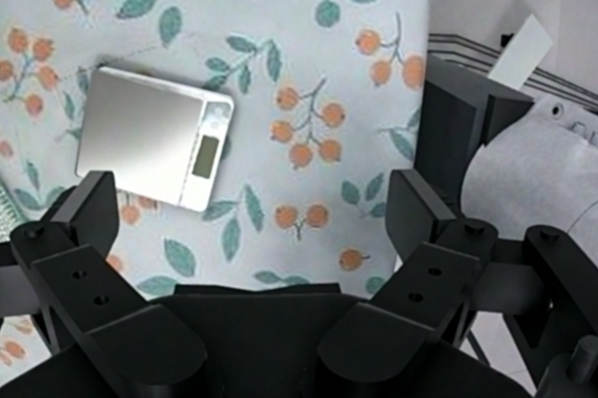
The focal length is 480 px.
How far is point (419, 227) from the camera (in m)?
0.116
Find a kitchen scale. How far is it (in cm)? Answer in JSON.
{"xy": [176, 139], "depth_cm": 39.4}
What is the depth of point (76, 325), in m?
0.064
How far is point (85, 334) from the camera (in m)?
0.061
